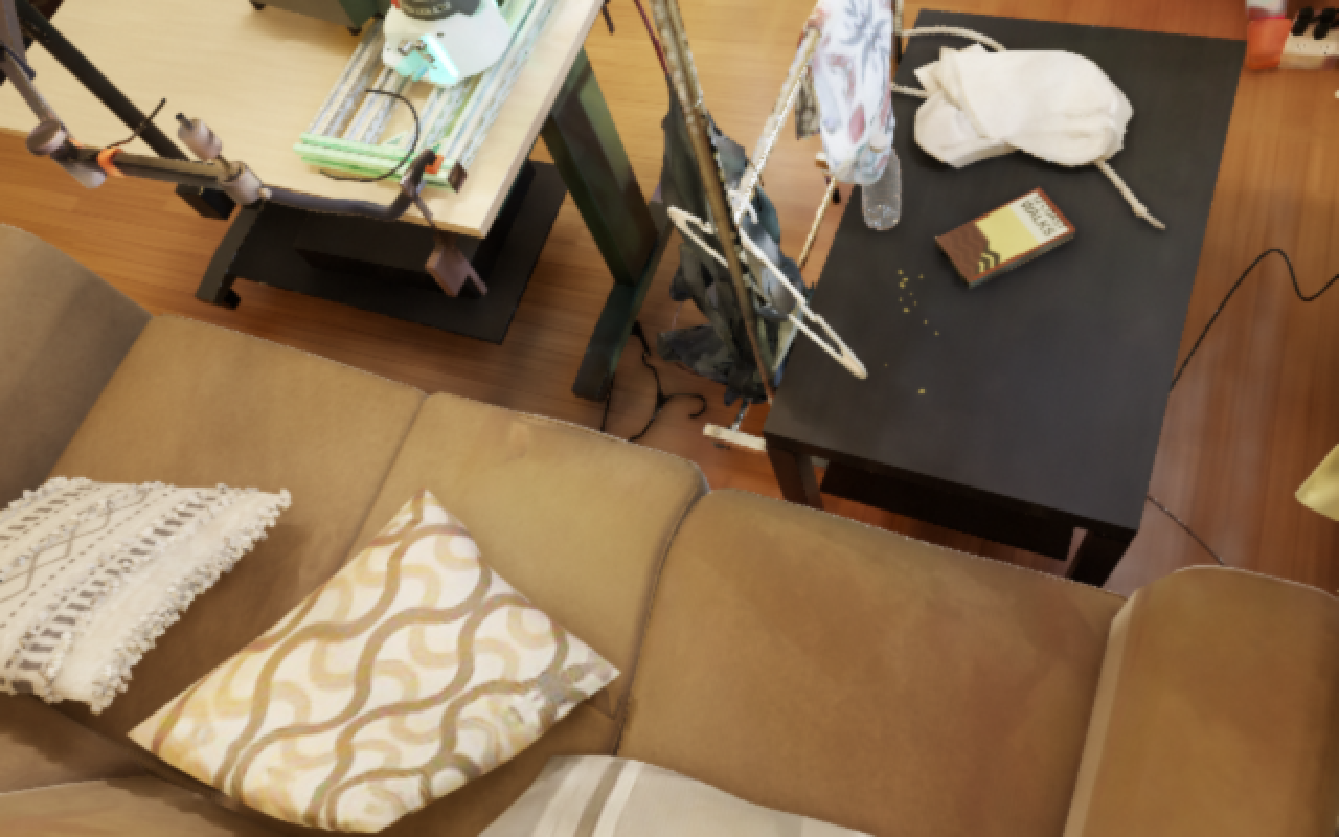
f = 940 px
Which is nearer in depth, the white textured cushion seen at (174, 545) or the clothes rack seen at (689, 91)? The clothes rack
